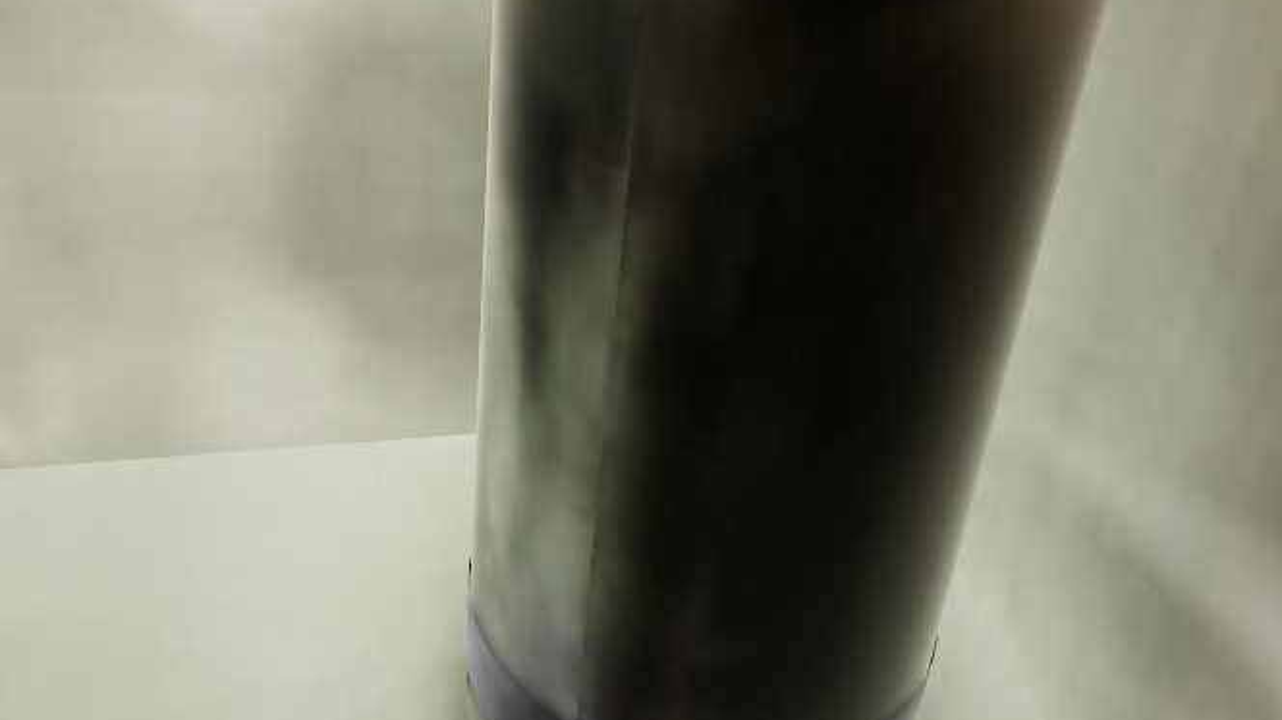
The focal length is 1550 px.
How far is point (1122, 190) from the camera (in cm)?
21.6
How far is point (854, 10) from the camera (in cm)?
14.3
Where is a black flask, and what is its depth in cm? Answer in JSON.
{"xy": [694, 124], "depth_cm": 15.3}
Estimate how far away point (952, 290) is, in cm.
16.6
